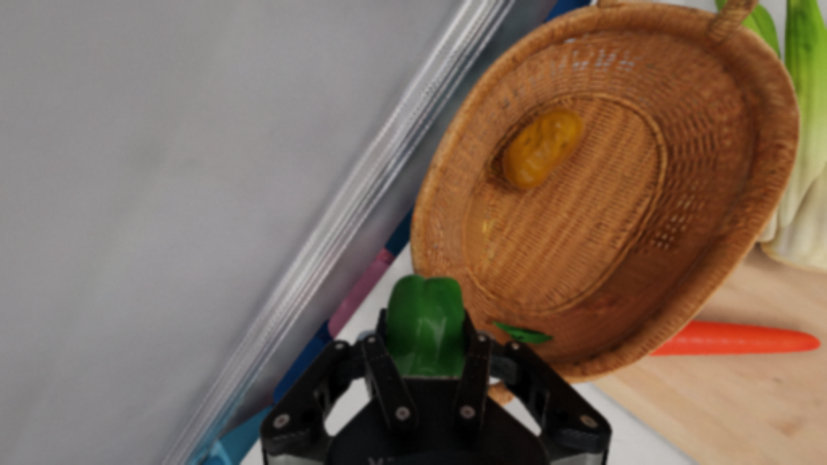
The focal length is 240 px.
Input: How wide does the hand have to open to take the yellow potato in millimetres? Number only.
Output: 56
